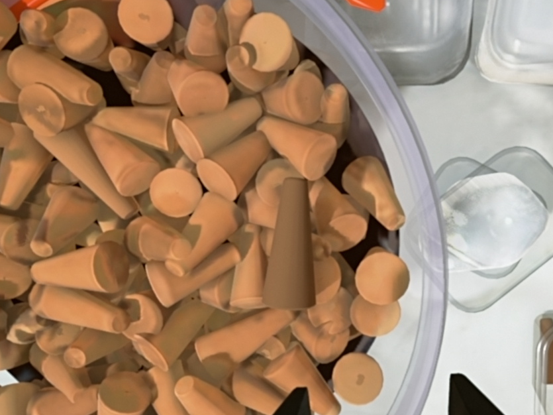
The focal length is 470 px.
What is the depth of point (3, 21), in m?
0.151
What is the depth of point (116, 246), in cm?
15.8
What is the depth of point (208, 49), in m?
0.159
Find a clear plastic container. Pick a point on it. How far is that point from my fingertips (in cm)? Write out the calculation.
Where the fingertips would meet: pixel (378, 399), depth ≈ 11.2 cm
Clear plastic container: pixel (525, 211), depth ≈ 24.9 cm
Ahead = object depth - fingertip depth = 24.9 - 11.2 = 13.7 cm
Right of the fingertips ≈ 8.8 cm
Down from the fingertips ≈ -5.7 cm
Distance = √(ahead² + right² + down²) = √(13.7² + 8.8² + (-5.7)²) = 17.3 cm
